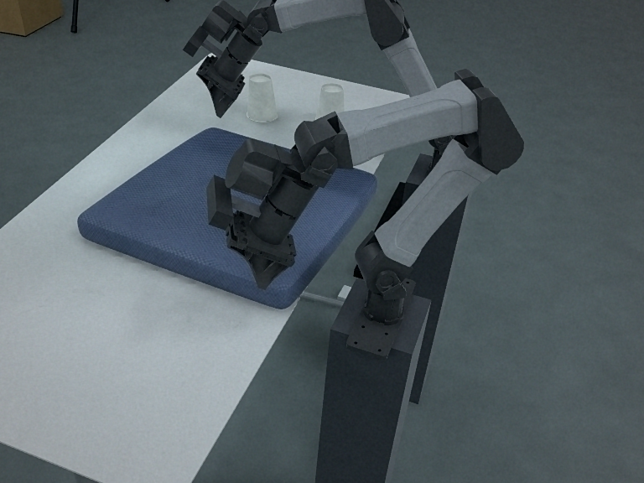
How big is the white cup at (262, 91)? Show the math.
Actual span ~ 11.8 cm
Edge pixels: (262, 73), (262, 122)
Span in pixels = 122 - 73 = 49 px
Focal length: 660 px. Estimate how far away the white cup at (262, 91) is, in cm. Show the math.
Distance from the camera = focal length * actual span / span in pixels = 660 * 11.8 / 49 = 158.9 cm
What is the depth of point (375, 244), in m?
1.046
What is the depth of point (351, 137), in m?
0.858
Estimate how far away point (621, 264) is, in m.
2.442
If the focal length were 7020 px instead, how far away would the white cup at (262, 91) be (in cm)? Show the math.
Distance from the camera = focal length * actual span / span in pixels = 7020 * 11.8 / 49 = 1690.5 cm
